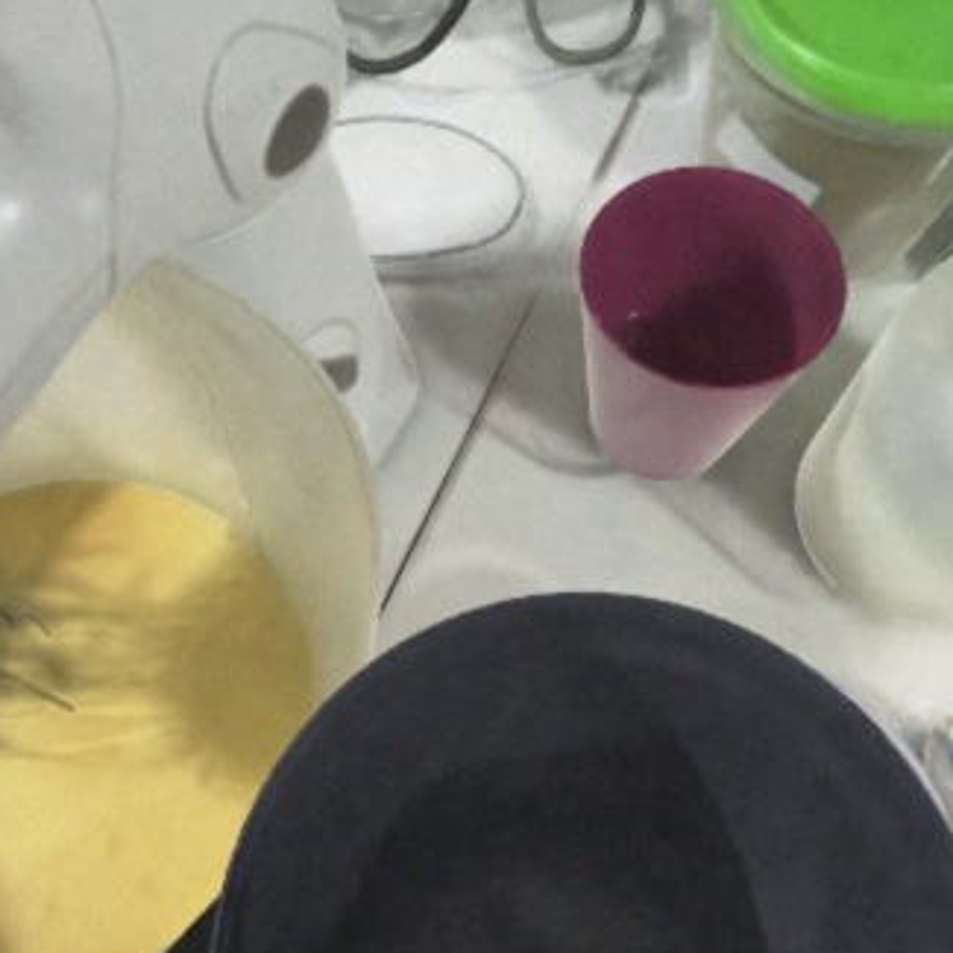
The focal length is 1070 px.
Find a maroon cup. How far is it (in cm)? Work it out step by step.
Pixel: (664, 400)
Edge pixels: (589, 406), (794, 193)
Size in the image = √((794 - 589)² + (406 - 193)²) = 296 px
Actual size ≈ 10.3 cm
Depth = focal length · actual size / size in the image = 1070 · 10.3 / 296 = 37.2 cm
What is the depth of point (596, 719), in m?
0.152
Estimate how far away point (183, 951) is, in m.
0.115
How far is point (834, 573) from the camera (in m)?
0.414
